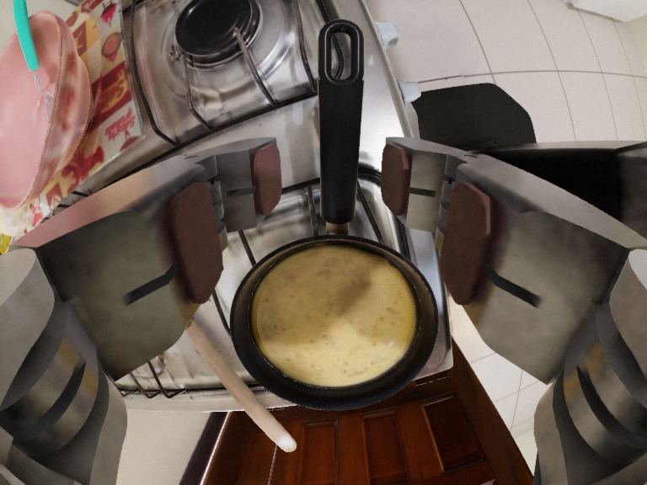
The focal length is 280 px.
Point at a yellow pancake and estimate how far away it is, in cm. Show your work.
Position in the image: (334, 314)
Endpoints: (247, 314), (422, 314)
Size in pixels = 422 - 247 = 175 px
Physical size: about 12.3 cm
Distance = focal length * physical size / size in pixels = 280 * 12.3 / 175 = 19.7 cm
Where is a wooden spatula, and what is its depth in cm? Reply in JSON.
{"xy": [235, 382], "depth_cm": 24.4}
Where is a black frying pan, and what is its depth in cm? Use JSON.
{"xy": [345, 114], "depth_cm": 10.8}
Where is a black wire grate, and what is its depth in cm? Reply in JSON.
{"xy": [185, 390], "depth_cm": 26.9}
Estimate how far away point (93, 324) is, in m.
0.041
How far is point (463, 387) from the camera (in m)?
0.649
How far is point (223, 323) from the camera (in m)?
0.207
